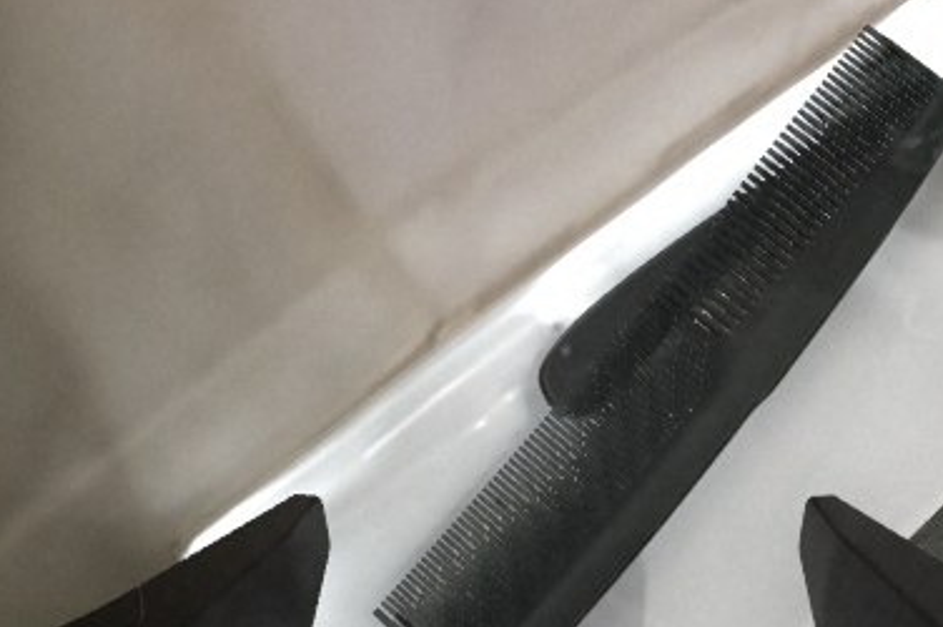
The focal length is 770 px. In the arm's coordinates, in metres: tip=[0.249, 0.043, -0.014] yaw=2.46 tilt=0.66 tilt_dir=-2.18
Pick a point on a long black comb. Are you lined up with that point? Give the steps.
Long black comb: pixel (482, 613)
Going straight down, the gripper lands at: (574, 536)
Error right in the picture ≈ -0.018 m
Error up in the picture ≈ -0.014 m
Picture right, in the arm's axes = (cos(yaw), sin(yaw)) = (cos(2.46), sin(2.46)) = (-0.777, 0.630)
Picture up, in the arm's axes = (-sin(yaw), cos(yaw)) = (-0.630, -0.777)
Move = error right × picture right + error up × picture up = -0.018 × (-0.777, 0.630) + (-0.014) × (-0.630, -0.777) = (0.023, 0.000) m
Goal = tip + move = (0.249, 0.043) + (0.023, 0.000) = (0.272, 0.043) m
Length of the move = √(0.023² + 0.000²) = 0.023 m
Lined up (within 0.02 m)? 0.023 ≥ 0.02, so no
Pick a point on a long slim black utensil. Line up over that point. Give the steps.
Long slim black utensil: pixel (590, 334)
Going straight down, the gripper lands at: (574, 536)
Error right in the picture ≈ 0.003 m
Error up in the picture ≈ 0.040 m
Picture right, in the arm's axes = (cos(yaw), sin(yaw)) = (cos(2.46), sin(2.46)) = (-0.777, 0.630)
Picture up, in the arm's axes = (-sin(yaw), cos(yaw)) = (-0.630, -0.777)
Move = error right × picture right + error up × picture up = 0.003 × (-0.777, 0.630) + 0.040 × (-0.630, -0.777) = (-0.028, -0.029) m
Goal = tip + move = (0.249, 0.043) + (-0.028, -0.029) = (0.221, 0.014) m
Length of the move = √((-0.028)² + (-0.029)²) = 0.040 m
Lined up already (within 0.02 m)? 0.040 ≥ 0.02, so no
